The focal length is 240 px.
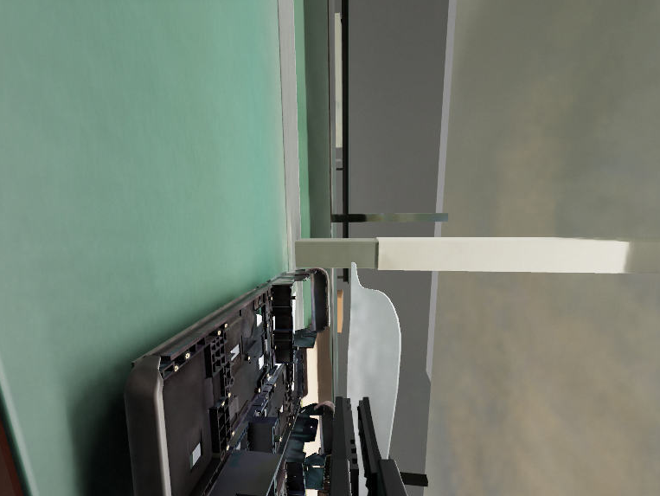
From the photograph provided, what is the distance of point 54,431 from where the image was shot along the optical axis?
73 millimetres

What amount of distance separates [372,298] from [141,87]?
145mm

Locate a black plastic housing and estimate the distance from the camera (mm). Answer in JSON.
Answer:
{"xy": [195, 396], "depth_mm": 113}

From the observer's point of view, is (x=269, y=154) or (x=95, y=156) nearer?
(x=95, y=156)

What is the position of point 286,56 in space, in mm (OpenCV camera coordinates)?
(-56, -247, 313)

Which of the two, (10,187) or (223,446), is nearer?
(10,187)

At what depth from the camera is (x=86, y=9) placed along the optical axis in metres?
0.081

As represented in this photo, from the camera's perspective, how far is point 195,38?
0.137 m

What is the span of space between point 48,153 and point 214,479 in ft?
0.492

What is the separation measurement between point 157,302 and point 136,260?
0.90 inches

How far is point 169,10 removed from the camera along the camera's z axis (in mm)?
117

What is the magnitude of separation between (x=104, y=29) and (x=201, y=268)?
0.107 metres

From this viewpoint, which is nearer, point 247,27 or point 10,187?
point 10,187

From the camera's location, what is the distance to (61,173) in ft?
0.245

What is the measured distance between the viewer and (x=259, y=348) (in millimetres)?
189

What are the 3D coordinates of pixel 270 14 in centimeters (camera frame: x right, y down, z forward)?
(-6.3, -24.6, 25.5)

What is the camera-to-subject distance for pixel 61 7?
0.245 feet

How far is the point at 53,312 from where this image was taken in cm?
7.3
